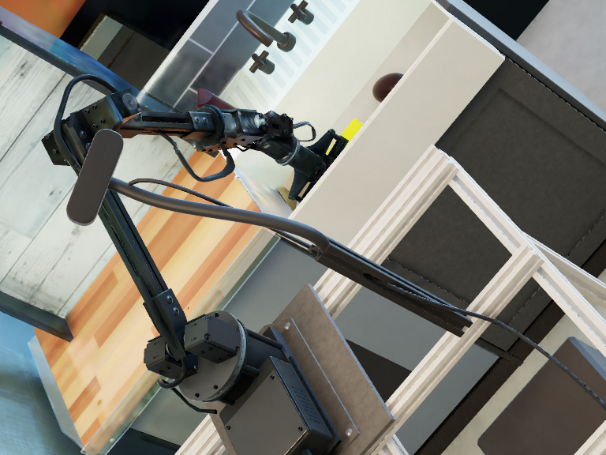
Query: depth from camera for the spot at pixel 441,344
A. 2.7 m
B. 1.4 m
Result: B
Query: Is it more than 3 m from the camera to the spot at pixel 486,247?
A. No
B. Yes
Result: A
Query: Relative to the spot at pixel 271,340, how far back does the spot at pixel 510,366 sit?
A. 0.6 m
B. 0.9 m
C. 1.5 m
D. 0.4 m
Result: A
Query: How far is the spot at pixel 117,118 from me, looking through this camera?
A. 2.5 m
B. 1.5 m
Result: B
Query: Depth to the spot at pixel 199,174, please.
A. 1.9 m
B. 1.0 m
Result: A
